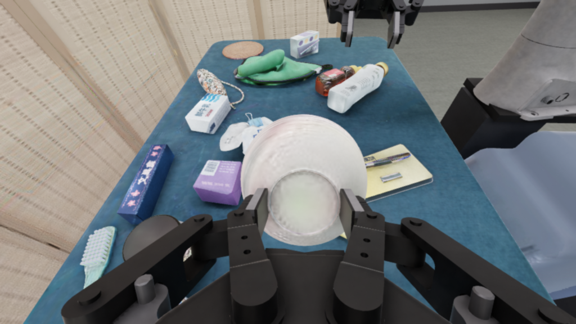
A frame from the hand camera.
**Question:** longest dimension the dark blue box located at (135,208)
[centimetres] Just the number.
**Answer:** 16.2

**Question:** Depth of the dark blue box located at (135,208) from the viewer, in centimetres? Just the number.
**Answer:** 35.7

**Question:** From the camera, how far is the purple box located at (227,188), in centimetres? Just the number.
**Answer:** 36.3

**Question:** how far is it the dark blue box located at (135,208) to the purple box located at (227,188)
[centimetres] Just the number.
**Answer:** 15.2

